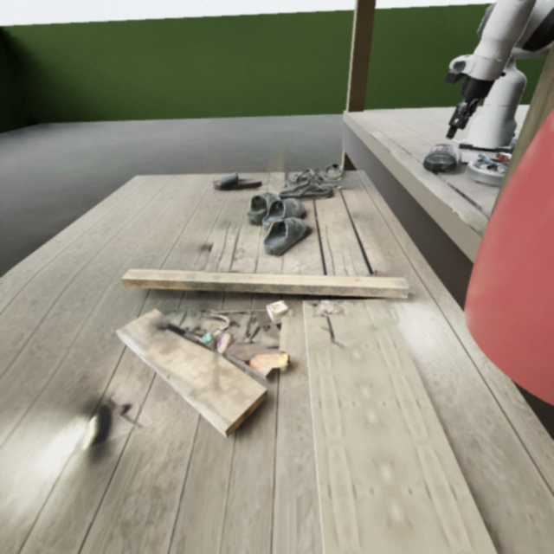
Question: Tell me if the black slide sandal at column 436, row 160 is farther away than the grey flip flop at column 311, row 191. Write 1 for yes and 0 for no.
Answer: 0

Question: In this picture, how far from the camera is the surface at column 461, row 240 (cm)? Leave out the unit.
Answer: 71.1

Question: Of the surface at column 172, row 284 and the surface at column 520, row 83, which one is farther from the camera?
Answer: surface at column 520, row 83

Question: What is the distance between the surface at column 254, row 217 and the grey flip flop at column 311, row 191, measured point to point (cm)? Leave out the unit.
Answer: 38.4

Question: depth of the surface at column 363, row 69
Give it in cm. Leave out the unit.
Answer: 206.7

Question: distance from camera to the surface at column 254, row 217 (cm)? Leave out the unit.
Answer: 115.7

